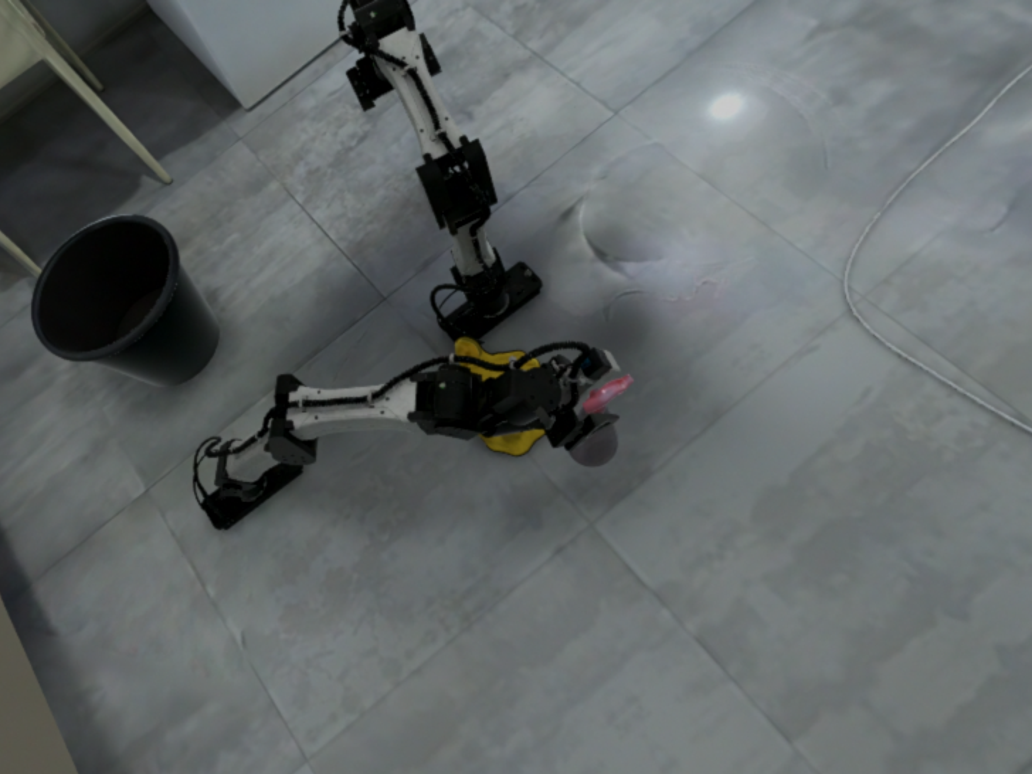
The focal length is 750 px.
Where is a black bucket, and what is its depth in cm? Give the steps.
Pixel: (119, 292)
Edges: (110, 369), (154, 220)
Size in pixels = √((154 - 110)² + (369 - 220)²) = 155 px
True size ≈ 28.8 cm
Distance from the camera = focal length × true size / size in pixels = 750 × 28.8 / 155 = 139.4 cm
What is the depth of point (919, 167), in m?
1.312
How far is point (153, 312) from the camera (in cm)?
129.0
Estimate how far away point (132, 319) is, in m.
1.562
